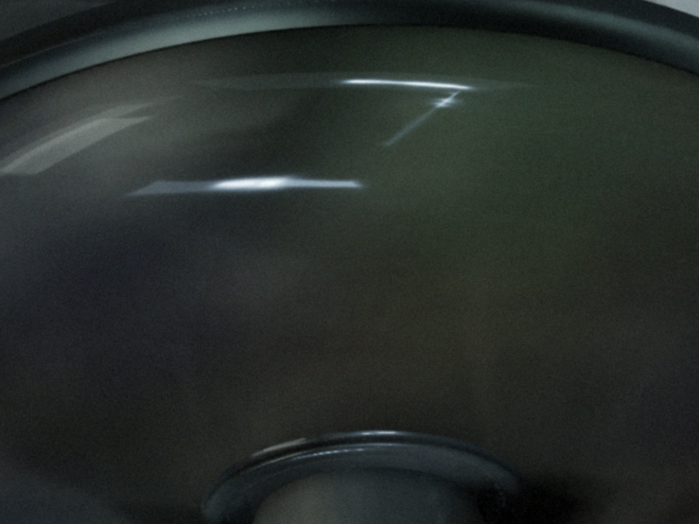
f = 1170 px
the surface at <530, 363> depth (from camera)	0.099 m
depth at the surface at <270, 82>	0.081 m
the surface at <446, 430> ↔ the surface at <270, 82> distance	0.040 m
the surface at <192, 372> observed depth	0.099 m
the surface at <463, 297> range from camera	0.093 m
